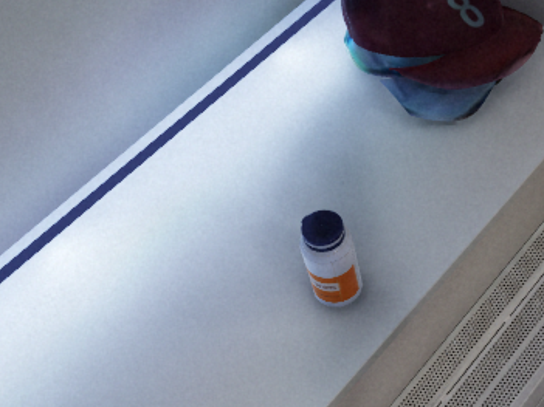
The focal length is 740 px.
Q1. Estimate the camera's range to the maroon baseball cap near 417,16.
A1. Roughly 81.8 centimeters.

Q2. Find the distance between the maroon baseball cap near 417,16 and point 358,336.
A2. Roughly 36.1 centimeters.

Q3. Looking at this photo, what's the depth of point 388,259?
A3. Roughly 76.7 centimeters.

